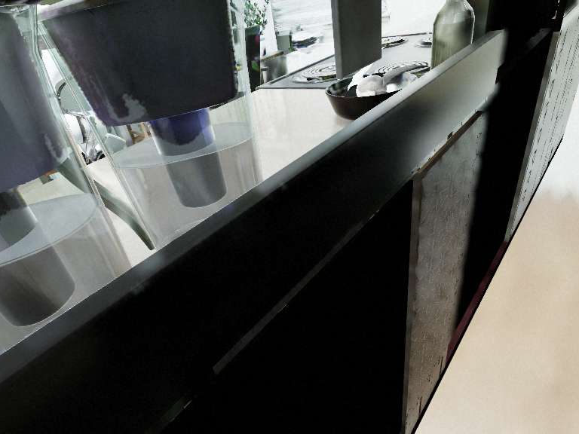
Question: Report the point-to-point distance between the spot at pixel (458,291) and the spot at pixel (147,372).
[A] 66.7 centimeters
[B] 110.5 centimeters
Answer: B

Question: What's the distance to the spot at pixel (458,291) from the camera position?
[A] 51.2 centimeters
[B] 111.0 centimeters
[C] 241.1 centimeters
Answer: B

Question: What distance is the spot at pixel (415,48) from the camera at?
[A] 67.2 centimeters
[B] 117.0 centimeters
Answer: B

